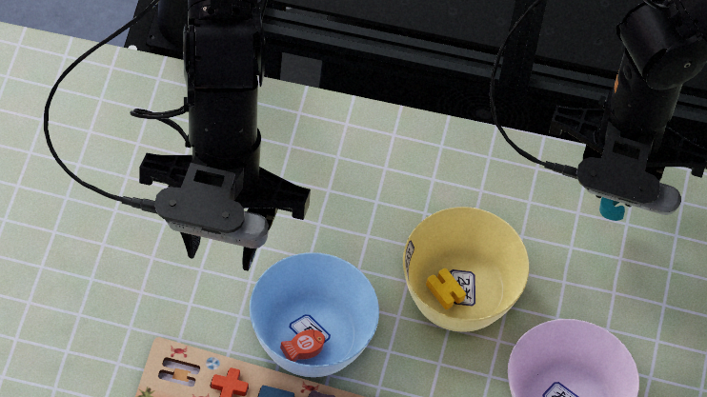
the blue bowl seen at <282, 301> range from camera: 2.46 m
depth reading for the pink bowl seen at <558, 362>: 2.45 m
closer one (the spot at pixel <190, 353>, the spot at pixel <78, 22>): the spot at pixel <190, 353>
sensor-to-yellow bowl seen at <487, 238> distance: 2.49 m
